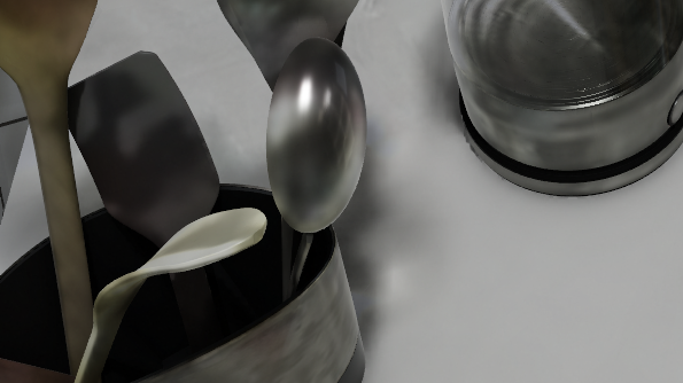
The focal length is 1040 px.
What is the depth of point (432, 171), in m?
0.701
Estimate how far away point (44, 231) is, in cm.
73.8
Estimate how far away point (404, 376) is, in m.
0.620
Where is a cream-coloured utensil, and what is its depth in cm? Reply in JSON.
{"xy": [219, 239], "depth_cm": 48.1}
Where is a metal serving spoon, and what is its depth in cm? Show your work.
Location: (325, 131)
Opposite edges: (267, 167), (361, 167)
Apparent size = 361 − 267 = 94 px
Physical size ≈ 4.2 cm
Distance = focal length × physical size / apparent size = 1040 × 4.2 / 94 = 46.5 cm
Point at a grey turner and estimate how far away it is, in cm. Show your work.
Location: (139, 145)
Opposite edges: (93, 177), (198, 125)
Apparent size = √((198 − 93)² + (177 − 125)²) = 117 px
Physical size ≈ 6.1 cm
Distance = focal length × physical size / apparent size = 1040 × 6.1 / 117 = 54.2 cm
